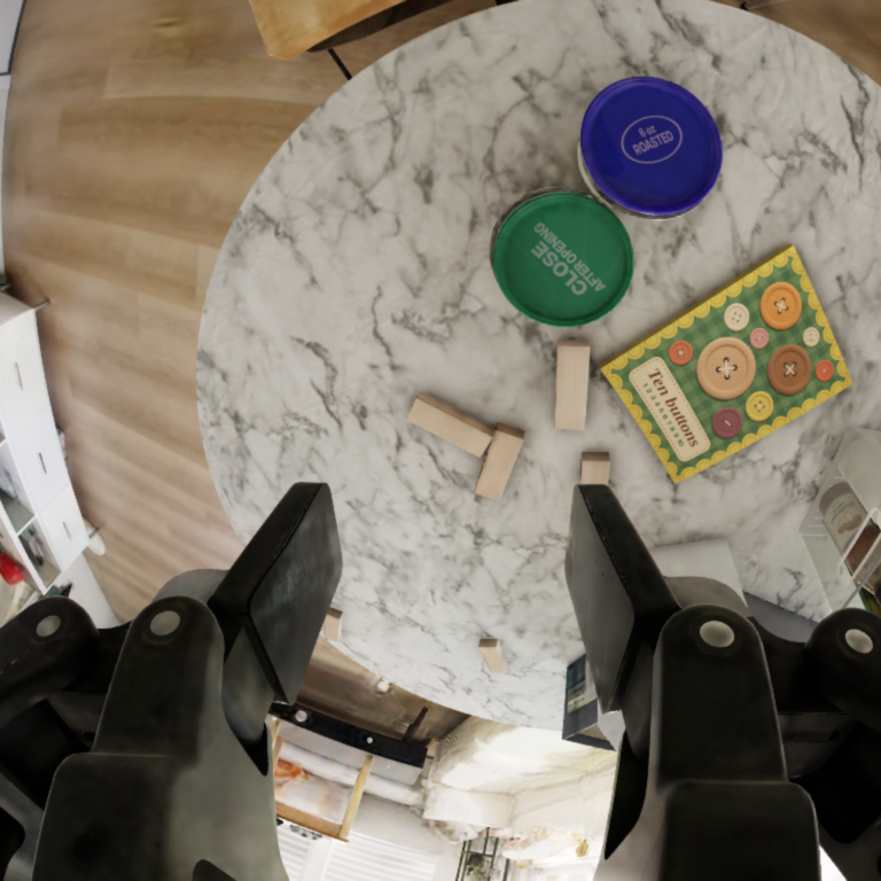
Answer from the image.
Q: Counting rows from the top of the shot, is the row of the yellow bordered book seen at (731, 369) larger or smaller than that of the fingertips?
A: Smaller
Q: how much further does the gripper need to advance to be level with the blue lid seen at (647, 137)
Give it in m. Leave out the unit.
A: 0.178
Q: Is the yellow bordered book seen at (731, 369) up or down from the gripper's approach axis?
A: down
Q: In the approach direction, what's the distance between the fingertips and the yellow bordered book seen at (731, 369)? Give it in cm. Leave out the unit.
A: 24.4
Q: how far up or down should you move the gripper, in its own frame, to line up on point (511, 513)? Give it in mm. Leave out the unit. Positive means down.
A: 187
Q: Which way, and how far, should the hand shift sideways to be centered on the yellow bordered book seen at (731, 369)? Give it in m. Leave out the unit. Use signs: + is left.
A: -0.214
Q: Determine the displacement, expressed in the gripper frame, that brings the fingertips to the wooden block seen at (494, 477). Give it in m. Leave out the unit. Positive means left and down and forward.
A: -0.026, 0.136, 0.299
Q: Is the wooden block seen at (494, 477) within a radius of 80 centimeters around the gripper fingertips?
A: Yes
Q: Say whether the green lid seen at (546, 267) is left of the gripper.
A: No
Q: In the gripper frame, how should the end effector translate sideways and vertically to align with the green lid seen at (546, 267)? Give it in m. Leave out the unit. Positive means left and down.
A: -0.050, -0.051
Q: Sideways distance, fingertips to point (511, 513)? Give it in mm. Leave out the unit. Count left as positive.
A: -45
